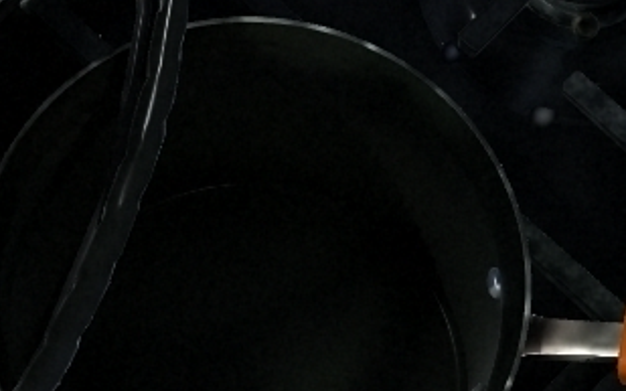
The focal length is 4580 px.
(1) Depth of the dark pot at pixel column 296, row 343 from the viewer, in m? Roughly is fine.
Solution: The dark pot at pixel column 296, row 343 has a depth from the camera of 1.7m.
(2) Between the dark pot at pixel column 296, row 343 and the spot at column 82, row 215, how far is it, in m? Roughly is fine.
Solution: The direct distance between the spot at column 82, row 215 and the dark pot at pixel column 296, row 343 works out to 0.1m.
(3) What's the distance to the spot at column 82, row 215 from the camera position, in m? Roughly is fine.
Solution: As far as I can tell, the spot at column 82, row 215 is 1.7m from the camera.
